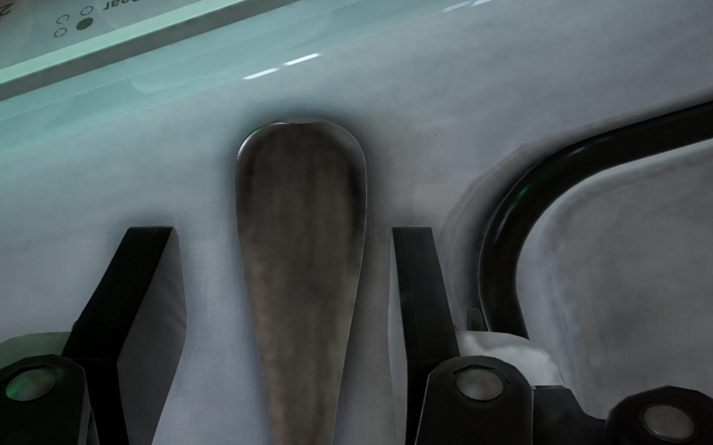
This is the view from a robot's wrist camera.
please estimate depth for the stove grate at (x=652, y=135)
(in centimeters)
13.8cm
Pick the farther one: pixel (x=301, y=363) or pixel (x=82, y=401).
pixel (x=301, y=363)
please estimate depth for the spoon at (x=311, y=228)
(in centimeters)
14.0cm
Pixel (x=173, y=217) and pixel (x=531, y=289): which of them is farther from the lens?
pixel (x=531, y=289)
